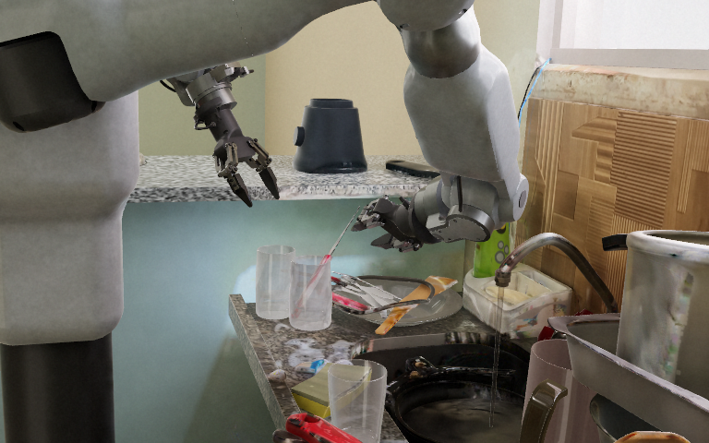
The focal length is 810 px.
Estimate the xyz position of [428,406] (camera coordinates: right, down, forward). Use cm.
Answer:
(11.4, 28.4, 123.7)

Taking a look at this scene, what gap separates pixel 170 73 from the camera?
705mm

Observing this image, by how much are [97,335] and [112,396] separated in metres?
0.14

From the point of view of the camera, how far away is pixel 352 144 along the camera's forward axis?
169.0cm

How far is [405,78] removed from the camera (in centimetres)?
82.5

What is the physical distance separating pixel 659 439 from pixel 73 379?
64.9cm

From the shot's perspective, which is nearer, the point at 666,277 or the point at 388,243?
the point at 666,277

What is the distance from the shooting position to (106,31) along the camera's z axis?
0.67 m

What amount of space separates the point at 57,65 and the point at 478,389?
830mm

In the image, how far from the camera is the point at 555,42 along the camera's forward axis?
145.7 centimetres

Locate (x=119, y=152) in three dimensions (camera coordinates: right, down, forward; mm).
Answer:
(-240, -70, 823)

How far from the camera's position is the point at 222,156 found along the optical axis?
4.489ft

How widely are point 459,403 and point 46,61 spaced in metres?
0.82

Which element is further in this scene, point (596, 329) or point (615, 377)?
point (596, 329)

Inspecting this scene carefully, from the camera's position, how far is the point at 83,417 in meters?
0.96

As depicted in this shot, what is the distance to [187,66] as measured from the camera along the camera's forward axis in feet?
2.30

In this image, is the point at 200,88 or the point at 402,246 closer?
the point at 402,246
